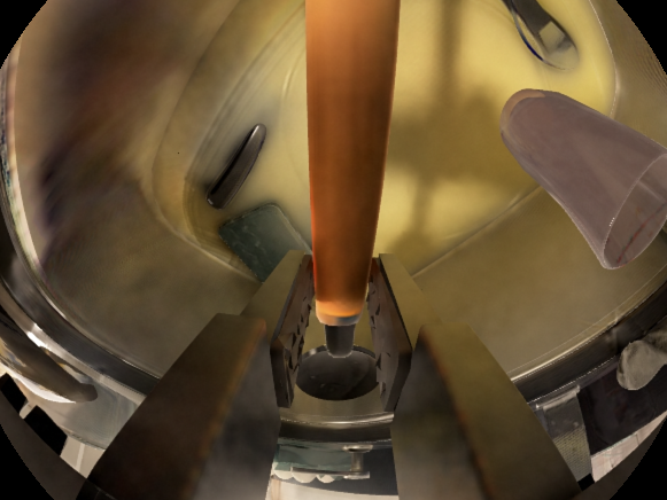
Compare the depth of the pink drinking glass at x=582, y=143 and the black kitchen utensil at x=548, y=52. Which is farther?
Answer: The black kitchen utensil.
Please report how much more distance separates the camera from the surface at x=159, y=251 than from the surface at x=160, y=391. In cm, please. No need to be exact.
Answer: Approx. 19 cm.
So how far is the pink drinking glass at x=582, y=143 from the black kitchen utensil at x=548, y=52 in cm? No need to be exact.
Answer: Approx. 10 cm.
